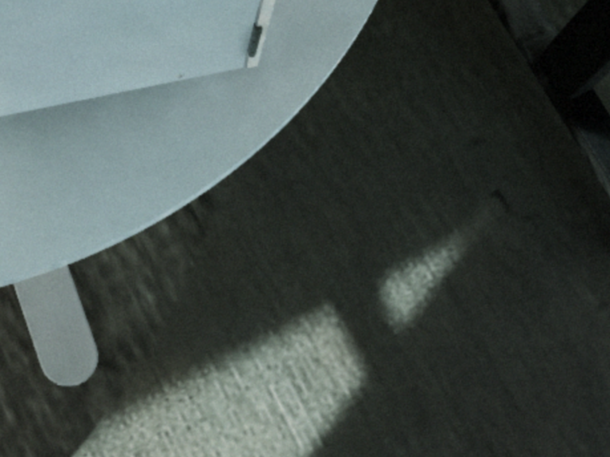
Query: Looking at this photo, what's the depth of the spot at column 29, row 77?
A. 0.71 m
B. 0.16 m
C. 0.33 m
D. 0.07 m
Result: A. 0.71 m
Query: Between the spot at column 112, row 75 and the spot at column 605, row 160, which is further from where the shot was taken?
A. the spot at column 605, row 160
B. the spot at column 112, row 75
Result: A. the spot at column 605, row 160
Query: Find the depth of the spot at column 501, row 13.
A. 14.66 m
B. 3.41 m
C. 7.07 m
D. 1.65 m
Result: D. 1.65 m
Query: What distance separates the spot at column 546, row 77 from the camera?
A. 1.08 m
B. 1.62 m
Result: B. 1.62 m
Query: Which object has the greater depth, the spot at column 597, row 121 or the spot at column 83, row 84?
A. the spot at column 83, row 84
B. the spot at column 597, row 121
Result: B. the spot at column 597, row 121
Query: Can you measure the spot at column 597, row 121 to the spot at column 83, row 84?
A. 1.04 m
B. 1.78 m
Result: A. 1.04 m
